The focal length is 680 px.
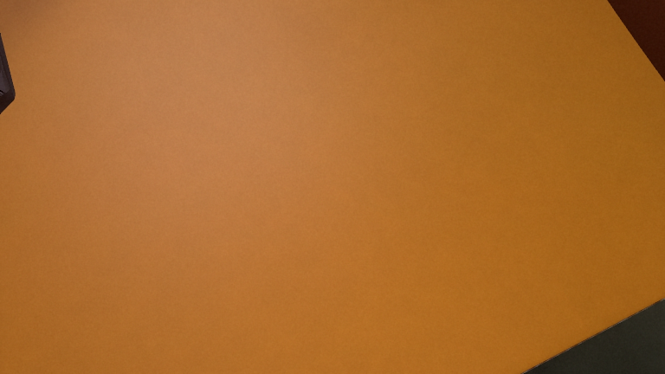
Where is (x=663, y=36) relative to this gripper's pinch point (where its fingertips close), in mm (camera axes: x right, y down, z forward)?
(104, -27, 126)

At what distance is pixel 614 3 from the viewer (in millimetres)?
227

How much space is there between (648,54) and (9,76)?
0.197 m

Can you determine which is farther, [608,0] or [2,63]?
[608,0]

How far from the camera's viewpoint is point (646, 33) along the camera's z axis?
0.724ft

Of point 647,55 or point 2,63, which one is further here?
point 647,55

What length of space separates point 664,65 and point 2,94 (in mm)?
200

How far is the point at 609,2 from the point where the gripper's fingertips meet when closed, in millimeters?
170

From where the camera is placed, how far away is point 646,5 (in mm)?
220

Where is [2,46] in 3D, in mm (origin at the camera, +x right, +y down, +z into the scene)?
(-45, -19, 93)

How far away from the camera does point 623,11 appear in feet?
0.739

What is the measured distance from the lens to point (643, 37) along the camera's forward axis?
221 mm

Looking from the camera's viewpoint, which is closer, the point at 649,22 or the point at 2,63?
the point at 2,63

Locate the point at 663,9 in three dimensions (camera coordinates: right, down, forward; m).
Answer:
(0.106, -0.057, 0.216)

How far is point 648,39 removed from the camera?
22.0cm

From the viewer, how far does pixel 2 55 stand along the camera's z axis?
9.3cm

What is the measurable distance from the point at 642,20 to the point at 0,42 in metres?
0.199

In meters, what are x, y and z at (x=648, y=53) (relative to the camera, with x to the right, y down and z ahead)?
(0.103, -0.044, 0.221)

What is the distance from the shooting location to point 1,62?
92 millimetres

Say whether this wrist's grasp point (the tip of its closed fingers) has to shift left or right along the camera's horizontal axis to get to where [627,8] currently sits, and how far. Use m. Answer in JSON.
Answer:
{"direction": "right", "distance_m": 0.095}

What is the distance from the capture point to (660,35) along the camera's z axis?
8.58 inches
